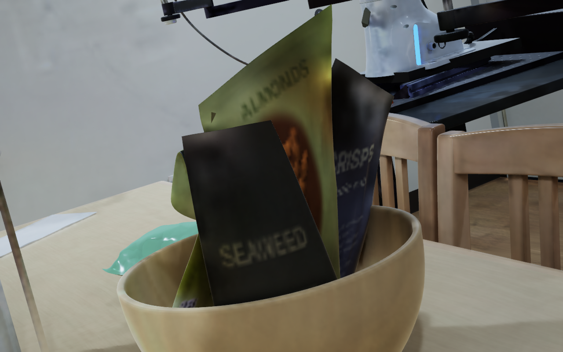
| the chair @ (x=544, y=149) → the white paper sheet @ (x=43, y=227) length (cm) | 96.8 |
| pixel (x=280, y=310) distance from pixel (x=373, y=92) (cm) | 24.7 |
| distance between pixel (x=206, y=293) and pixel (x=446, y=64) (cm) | 103.6 |
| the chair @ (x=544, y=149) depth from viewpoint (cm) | 111.8 |
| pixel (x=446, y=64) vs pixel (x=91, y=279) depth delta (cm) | 40.6 |
